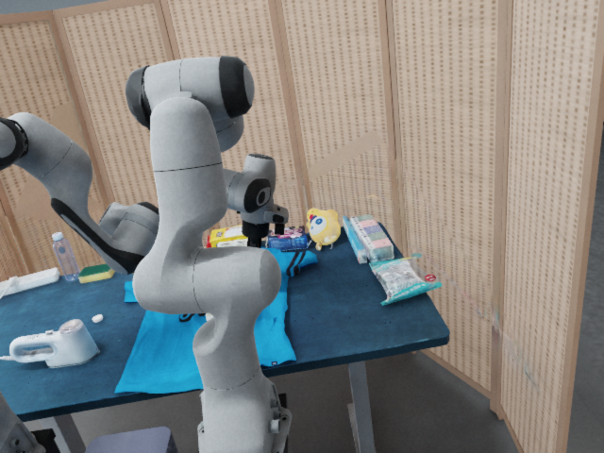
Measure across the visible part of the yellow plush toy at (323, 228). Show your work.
Physical size ≈ 12.4 cm
Edge pixels: (323, 210), (323, 245)
Size in the image = 245 − 210 = 35 px
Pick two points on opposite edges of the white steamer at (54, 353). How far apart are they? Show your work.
Physical size ≈ 9.8 cm
Edge pixels: (48, 331), (59, 367)
Size in the image = √((59 − 48)² + (367 − 331)²) = 38 px
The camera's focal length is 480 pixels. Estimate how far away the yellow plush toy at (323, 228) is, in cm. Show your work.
Distance = focal length × physical size / size in the image = 480 × 12.4 / 35 = 170.1 cm
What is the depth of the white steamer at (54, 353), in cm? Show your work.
Distance = focal length × physical size / size in the image = 480 × 9.8 / 38 = 123.8 cm
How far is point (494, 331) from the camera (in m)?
1.734
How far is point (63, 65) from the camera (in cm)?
214.3
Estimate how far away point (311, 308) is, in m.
1.308
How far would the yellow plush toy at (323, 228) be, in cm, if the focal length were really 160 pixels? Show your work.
Distance = focal length × physical size / size in the image = 160 × 12.4 / 35 = 56.7 cm
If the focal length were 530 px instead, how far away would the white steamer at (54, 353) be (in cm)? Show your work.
Distance = focal length × physical size / size in the image = 530 × 9.8 / 38 = 136.7 cm
